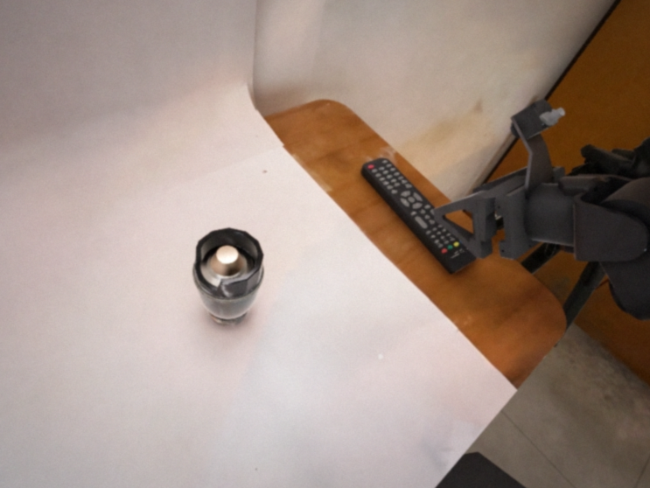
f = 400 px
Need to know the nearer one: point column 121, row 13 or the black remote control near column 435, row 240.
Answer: The closer one is point column 121, row 13.
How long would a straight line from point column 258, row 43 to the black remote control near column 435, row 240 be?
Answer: Straight line: 13.5 inches.
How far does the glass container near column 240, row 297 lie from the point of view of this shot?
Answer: 13.4 inches.
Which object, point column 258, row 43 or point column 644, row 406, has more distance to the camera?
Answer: Point column 644, row 406.
